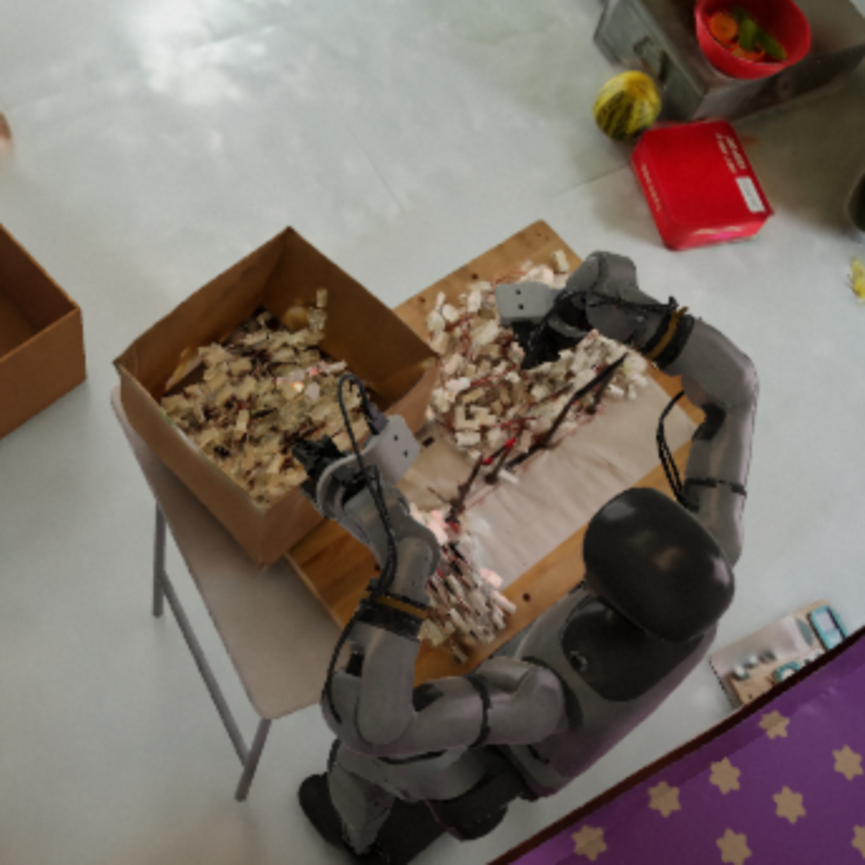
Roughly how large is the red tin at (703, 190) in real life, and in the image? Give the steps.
True size ≈ 29.2 cm
Edges: (680, 125), (721, 238)
Size in the image = √((721 − 680)² + (238 − 125)²) = 120 px
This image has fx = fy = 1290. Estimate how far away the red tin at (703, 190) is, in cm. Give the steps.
Distance from the camera = focal length × true size ÷ size in the image = 1290 × 29.2 ÷ 120 = 313.9 cm
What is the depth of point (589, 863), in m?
1.771
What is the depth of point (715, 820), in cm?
182.9
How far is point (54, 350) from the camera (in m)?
2.357
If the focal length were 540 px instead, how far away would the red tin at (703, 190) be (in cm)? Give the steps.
Distance from the camera = focal length × true size ÷ size in the image = 540 × 29.2 ÷ 120 = 131.4 cm
